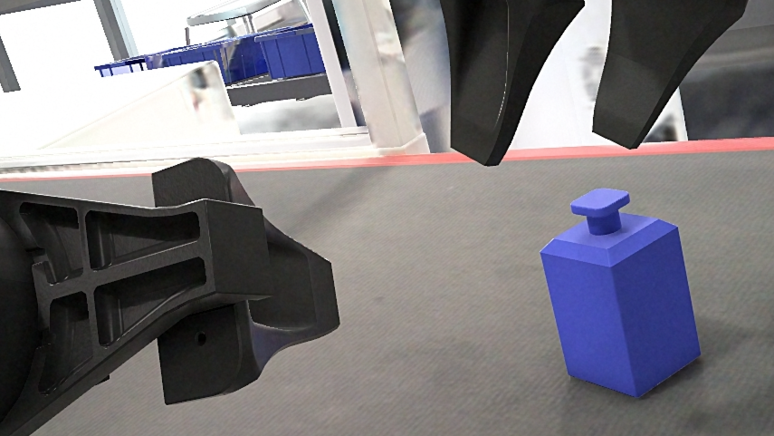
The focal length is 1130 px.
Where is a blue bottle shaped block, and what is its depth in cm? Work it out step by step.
Pixel: (630, 328)
Opposite edges: (597, 189), (644, 394)
Apparent size = √((644 - 597)² + (394 - 189)²) = 210 px
True size ≈ 9.7 cm
Depth = focal length · true size / apparent size = 1130 · 9.7 / 210 = 52.2 cm
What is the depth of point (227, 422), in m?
0.621
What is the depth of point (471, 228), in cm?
78.7
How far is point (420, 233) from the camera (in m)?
0.807
